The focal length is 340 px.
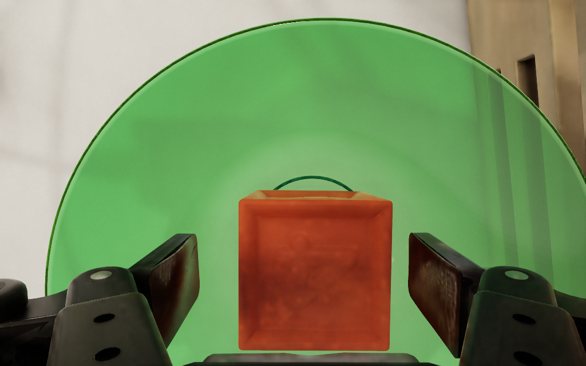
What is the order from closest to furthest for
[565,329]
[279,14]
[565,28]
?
[565,329]
[565,28]
[279,14]

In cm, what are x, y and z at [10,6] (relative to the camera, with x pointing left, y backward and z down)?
(14.0, -16.6, -8.8)

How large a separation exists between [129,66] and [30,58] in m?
0.050

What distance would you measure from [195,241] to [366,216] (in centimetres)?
5.9

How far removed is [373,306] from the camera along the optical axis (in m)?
0.120

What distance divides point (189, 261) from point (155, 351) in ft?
0.221

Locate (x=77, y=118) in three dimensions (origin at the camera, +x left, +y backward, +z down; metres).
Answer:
(0.110, -0.171, -0.033)

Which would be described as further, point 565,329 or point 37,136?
point 37,136

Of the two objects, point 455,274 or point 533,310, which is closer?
point 533,310

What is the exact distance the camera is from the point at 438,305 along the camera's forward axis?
0.088m

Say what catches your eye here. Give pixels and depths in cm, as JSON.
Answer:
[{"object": "orange block", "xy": [295, 247], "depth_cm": 11.9}]

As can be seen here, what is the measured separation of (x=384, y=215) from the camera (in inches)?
4.58

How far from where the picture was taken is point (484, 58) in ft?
0.503

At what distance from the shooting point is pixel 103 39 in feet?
0.548

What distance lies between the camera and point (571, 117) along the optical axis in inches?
4.54

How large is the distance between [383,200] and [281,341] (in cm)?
6.1

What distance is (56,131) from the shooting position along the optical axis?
17.1cm

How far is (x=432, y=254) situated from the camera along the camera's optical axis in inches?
3.58
